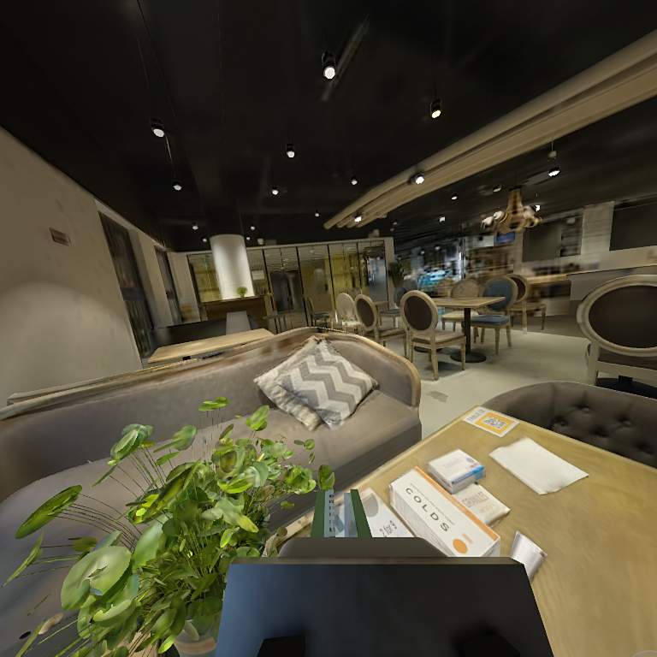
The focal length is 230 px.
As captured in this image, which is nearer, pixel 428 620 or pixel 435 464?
pixel 428 620

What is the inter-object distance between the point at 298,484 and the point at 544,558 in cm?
39.2

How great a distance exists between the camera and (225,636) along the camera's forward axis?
18 mm

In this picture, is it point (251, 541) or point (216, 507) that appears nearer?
point (216, 507)

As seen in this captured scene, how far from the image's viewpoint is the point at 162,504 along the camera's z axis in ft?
0.633

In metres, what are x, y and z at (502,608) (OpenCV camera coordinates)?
(0.015, 0.024, 0.019)

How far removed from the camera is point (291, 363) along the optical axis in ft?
4.265

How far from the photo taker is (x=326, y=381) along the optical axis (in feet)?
3.889

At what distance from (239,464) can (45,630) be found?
0.196 metres

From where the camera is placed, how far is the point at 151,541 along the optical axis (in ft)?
0.728

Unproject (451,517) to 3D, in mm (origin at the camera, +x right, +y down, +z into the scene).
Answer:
(199, 306, 366)

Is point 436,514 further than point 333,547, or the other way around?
point 436,514

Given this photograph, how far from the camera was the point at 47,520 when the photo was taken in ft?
0.793

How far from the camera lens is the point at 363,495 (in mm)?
477

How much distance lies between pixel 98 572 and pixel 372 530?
38.5cm

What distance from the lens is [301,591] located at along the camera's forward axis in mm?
20

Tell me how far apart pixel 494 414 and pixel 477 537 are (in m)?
0.454

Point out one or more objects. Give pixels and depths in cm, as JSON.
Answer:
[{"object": "qr code card", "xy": [497, 426], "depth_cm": 63.3}, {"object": "flat white rectangle", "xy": [543, 475], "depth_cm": 47.0}, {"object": "green potted plant", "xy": [119, 600], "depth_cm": 18.0}, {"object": "grey zigzag cushion", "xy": [331, 385], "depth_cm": 117.3}]
